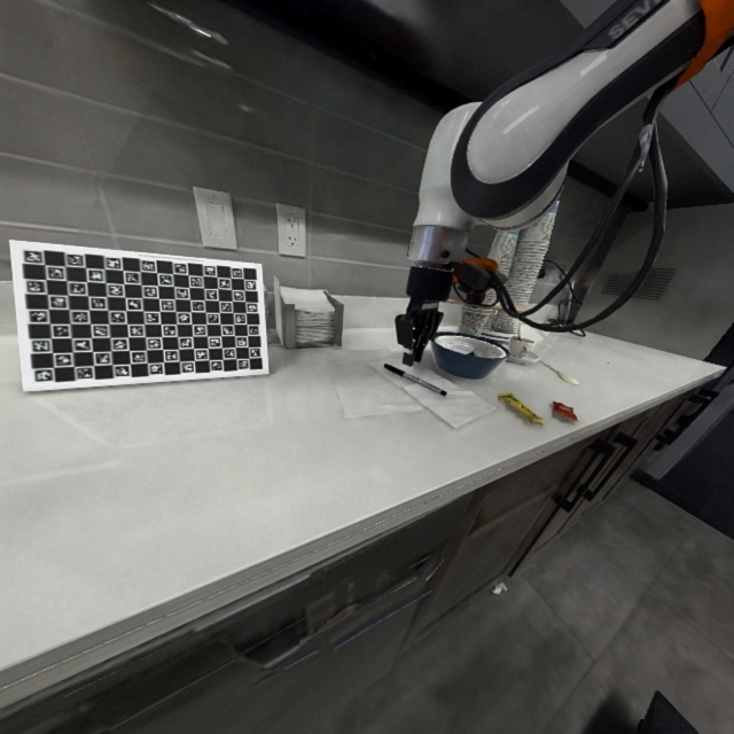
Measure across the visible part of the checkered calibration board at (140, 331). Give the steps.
Real size ≈ 20.3 cm
Edge pixels: (135, 252), (144, 382)
Size in pixels = √((144 - 135)² + (382 - 252)²) = 130 px
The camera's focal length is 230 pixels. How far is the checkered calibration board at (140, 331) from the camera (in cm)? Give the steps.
Distance = focal length · real size / size in pixels = 230 · 20.3 / 130 = 35.9 cm
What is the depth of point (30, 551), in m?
0.166
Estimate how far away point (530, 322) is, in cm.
25.4
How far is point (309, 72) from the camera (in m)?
0.498
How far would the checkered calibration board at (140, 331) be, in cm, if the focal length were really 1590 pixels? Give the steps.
Distance = focal length · real size / size in pixels = 1590 · 20.3 / 130 = 248.3 cm
